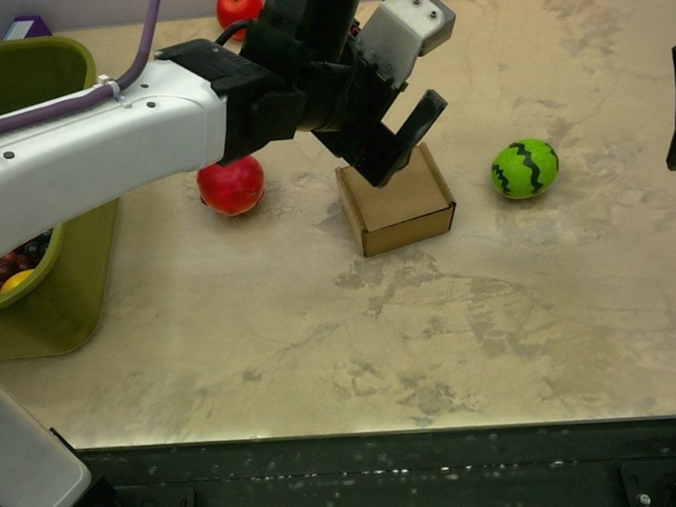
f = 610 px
**What's the depth to the green striped watermelon near (539, 166)?
(a) 425 mm (b) 734 mm (c) 246 mm (d) 143 mm**
b

**Give me the depth of the spot at pixel (527, 111).
(a) 862 mm (b) 1286 mm**
a

**Tell me which of the spot at pixel (468, 37) and the spot at pixel (608, 468) sits nearer to the lens.
(a) the spot at pixel (468, 37) (b) the spot at pixel (608, 468)**
b

**Distance of the spot at pixel (468, 37) relative to the green striped watermelon near (539, 166)?
(a) 316 mm (b) 212 mm**
a

**depth from camera for the spot at pixel (407, 49)
(a) 502 mm (b) 1013 mm**
a

**What distance separates the spot at pixel (22, 347) from the camera?
(a) 1165 mm (b) 680 mm**
b

